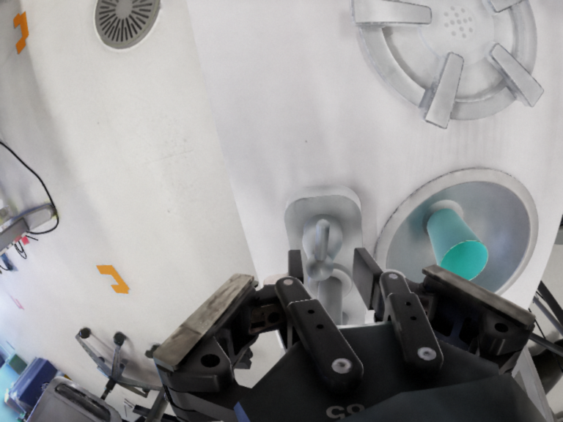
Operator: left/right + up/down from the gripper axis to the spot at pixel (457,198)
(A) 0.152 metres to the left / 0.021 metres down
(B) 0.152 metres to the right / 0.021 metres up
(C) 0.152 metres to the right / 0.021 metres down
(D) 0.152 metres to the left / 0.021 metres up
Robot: (B) 0.152 metres to the right / 0.021 metres up
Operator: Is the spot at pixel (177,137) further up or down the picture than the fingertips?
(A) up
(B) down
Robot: (A) up
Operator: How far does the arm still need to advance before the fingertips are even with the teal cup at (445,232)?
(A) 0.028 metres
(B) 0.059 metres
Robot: (B) 0.059 metres
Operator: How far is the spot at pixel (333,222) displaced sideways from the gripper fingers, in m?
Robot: 0.010 metres to the right
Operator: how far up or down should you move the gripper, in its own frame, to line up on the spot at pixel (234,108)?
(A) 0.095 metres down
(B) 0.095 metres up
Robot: (B) 0.095 metres up
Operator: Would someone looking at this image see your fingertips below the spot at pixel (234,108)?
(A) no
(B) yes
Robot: (B) yes
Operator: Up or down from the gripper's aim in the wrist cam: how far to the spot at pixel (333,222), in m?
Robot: 0.015 metres up
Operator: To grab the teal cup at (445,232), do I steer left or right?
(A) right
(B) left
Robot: (A) right
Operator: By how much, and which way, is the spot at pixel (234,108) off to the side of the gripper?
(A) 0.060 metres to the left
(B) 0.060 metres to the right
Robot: (A) 0.060 metres to the left
